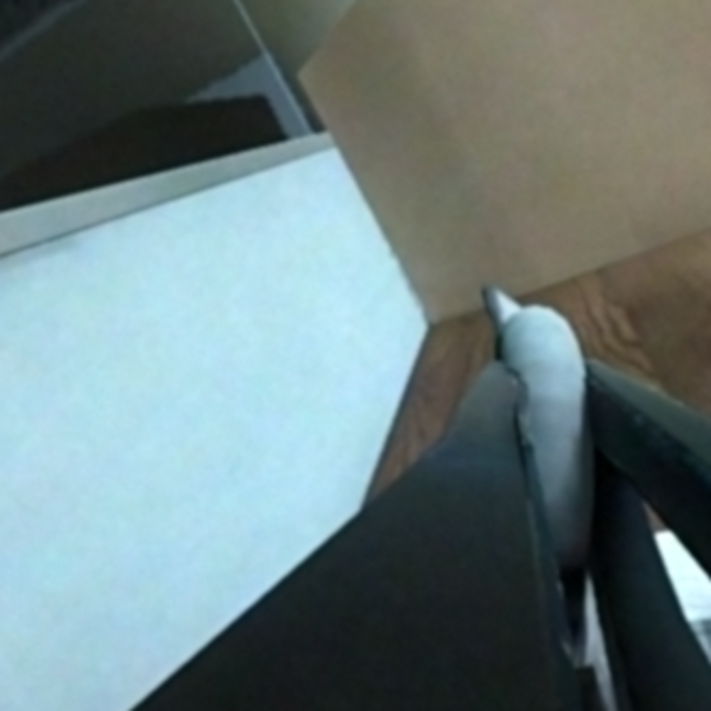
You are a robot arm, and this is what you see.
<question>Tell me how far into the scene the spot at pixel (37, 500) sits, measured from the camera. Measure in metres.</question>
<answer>Roughly 0.307 m from the viewpoint.</answer>
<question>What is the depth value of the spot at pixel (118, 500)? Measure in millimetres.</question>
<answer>Around 338 mm.</answer>
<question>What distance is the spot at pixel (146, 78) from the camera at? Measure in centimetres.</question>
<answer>The spot at pixel (146, 78) sits about 49.9 cm away.</answer>
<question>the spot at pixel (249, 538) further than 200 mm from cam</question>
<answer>yep</answer>
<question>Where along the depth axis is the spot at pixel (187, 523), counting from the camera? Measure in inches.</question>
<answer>I'd estimate 14.5 in.</answer>
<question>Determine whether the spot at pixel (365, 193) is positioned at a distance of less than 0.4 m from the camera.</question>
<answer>nope</answer>
